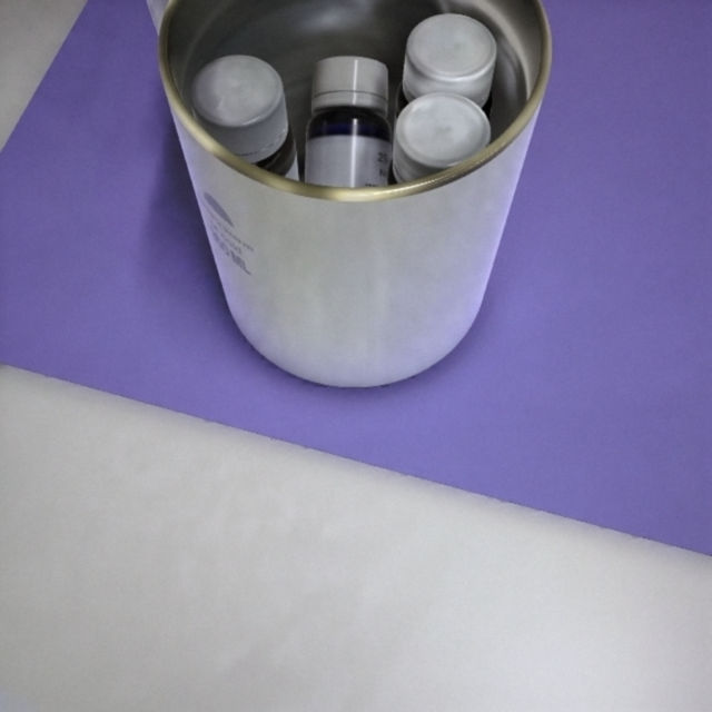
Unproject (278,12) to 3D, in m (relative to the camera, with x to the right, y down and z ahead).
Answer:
(-0.020, -0.089, 0.212)

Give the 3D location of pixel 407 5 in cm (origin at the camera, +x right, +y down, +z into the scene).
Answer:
(1.4, -9.2, 21.4)

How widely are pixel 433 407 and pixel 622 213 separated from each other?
0.096m

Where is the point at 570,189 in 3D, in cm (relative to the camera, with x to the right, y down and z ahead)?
(7.3, -5.7, 27.9)

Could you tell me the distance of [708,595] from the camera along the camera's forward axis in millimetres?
225

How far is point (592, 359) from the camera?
25.2cm

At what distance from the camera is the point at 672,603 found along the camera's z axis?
0.736ft

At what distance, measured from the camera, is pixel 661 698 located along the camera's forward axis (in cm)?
21.4

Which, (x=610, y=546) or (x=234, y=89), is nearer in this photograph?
(x=234, y=89)

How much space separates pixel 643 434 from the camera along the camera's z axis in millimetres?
242

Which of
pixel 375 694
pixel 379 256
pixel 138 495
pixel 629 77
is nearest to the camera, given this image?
pixel 379 256

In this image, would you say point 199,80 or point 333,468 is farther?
point 333,468

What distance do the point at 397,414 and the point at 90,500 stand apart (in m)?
0.093

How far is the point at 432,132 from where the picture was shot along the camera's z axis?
17.8 centimetres

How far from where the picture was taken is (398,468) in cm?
23.7

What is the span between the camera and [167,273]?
264mm

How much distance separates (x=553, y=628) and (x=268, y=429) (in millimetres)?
97

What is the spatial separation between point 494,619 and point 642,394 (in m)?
0.081

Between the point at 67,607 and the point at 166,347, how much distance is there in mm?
80

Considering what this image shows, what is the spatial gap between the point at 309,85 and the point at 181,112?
8.4cm

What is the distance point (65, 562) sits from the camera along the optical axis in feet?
0.750

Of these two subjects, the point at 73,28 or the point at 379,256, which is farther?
the point at 73,28

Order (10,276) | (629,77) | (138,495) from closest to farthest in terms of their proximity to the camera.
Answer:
1. (138,495)
2. (10,276)
3. (629,77)
